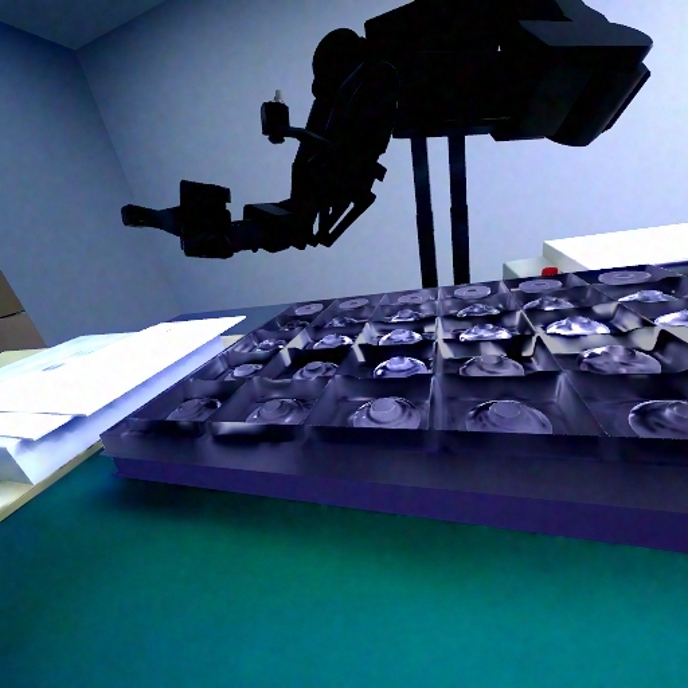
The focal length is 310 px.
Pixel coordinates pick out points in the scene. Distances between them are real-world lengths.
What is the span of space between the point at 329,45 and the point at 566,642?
38.19 inches

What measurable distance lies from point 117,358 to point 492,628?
0.383 metres

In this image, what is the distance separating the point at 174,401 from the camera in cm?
24.4

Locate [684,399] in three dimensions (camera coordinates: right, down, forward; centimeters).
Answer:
(16.7, 2.7, 15.2)

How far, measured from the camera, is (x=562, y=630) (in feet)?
0.343

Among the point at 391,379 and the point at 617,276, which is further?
the point at 617,276

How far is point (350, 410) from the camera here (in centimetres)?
19.7

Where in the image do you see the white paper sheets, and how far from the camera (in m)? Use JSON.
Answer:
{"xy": [93, 387], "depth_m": 0.269}

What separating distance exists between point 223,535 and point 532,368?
20.8cm

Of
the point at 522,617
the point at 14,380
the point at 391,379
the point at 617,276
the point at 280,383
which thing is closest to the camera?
the point at 522,617

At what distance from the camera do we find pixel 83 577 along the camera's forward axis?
0.154 meters

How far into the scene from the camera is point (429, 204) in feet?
2.873

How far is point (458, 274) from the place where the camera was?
929 millimetres

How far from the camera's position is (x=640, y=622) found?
0.103 metres

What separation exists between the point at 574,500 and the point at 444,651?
73 mm

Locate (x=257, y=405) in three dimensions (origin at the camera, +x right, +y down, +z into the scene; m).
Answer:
(-0.063, 0.044, 0.225)

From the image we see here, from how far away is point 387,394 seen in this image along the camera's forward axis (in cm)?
20.4

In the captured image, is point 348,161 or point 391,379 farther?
point 348,161
